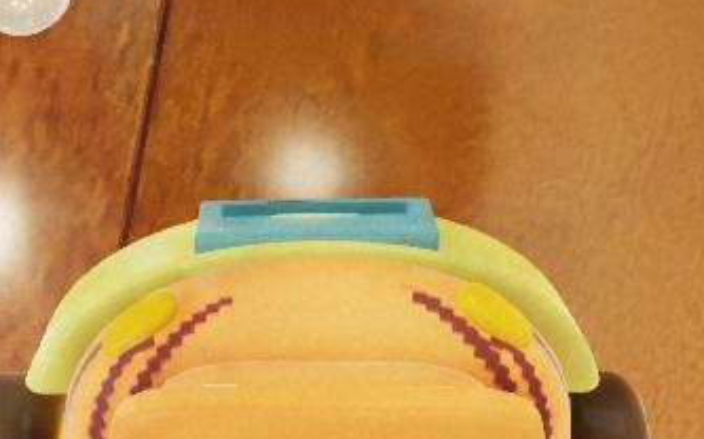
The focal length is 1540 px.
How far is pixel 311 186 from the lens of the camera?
30.0cm

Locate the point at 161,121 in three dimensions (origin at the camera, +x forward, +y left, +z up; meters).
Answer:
(0.294, 0.036, 0.019)

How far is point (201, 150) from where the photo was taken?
29.7cm

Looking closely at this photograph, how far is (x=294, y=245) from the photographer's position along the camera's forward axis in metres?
0.200

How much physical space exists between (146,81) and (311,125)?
0.033 metres

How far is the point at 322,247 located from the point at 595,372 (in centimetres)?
4.1

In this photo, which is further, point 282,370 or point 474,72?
point 474,72

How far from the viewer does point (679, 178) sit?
0.998 ft

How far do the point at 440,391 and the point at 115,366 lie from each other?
4.3 centimetres

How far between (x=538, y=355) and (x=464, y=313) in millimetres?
11

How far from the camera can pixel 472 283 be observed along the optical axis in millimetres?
196

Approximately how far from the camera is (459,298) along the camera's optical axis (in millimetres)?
194

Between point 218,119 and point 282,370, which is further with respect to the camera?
point 218,119

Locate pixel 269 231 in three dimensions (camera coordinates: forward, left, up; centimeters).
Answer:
(20.1, 1.1, -0.2)

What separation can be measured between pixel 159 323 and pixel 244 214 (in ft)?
0.096

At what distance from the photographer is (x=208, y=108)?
0.294 m

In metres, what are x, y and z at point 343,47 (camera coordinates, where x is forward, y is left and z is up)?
(0.293, 0.002, 0.032)

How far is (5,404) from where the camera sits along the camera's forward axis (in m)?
0.212

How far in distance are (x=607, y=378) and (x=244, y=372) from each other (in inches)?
2.53

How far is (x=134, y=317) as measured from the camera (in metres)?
0.192
